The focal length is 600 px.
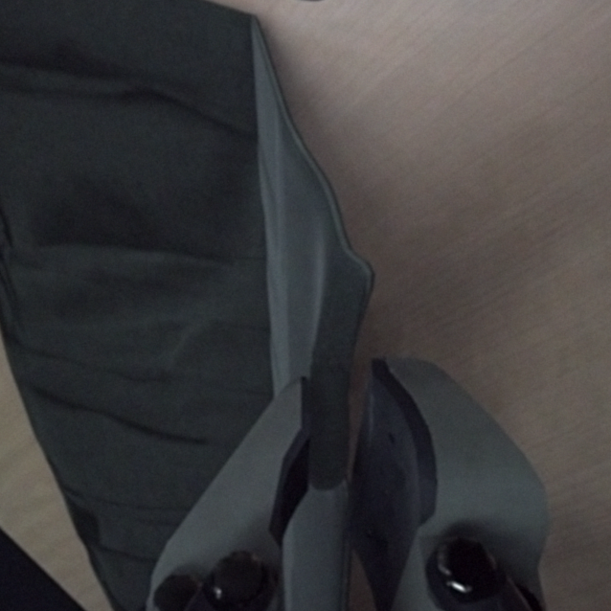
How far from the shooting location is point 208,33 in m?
0.301

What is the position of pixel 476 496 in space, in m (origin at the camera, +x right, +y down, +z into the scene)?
(0.025, 0.028, 0.088)

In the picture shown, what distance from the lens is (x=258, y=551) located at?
9.7 centimetres

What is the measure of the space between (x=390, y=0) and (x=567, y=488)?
0.931 feet

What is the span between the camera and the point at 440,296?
32.8 cm

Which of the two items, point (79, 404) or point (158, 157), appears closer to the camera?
point (158, 157)

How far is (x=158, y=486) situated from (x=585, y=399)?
309mm

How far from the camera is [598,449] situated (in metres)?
0.337

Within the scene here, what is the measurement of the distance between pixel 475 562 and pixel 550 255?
247 mm

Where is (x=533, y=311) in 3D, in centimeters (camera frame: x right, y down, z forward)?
(11.9, 0.3, 31.5)

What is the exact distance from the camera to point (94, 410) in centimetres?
44.7

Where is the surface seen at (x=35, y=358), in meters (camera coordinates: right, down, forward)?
(-0.200, 0.039, 0.443)

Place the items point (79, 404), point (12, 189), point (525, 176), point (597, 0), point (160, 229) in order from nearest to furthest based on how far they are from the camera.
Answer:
point (597, 0), point (525, 176), point (160, 229), point (12, 189), point (79, 404)

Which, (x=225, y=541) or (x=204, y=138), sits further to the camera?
(x=204, y=138)

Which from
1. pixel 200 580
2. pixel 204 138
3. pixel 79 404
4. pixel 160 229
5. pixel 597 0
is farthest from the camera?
pixel 79 404

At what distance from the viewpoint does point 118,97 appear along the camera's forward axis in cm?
33.1

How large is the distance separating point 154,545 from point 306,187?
0.414 meters

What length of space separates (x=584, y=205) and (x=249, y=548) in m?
0.251

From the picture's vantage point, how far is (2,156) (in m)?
0.375

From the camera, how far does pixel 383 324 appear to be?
34.6cm

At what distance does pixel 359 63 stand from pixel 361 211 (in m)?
0.073

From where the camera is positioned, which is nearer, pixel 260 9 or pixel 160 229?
pixel 260 9

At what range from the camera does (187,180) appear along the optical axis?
34.0cm
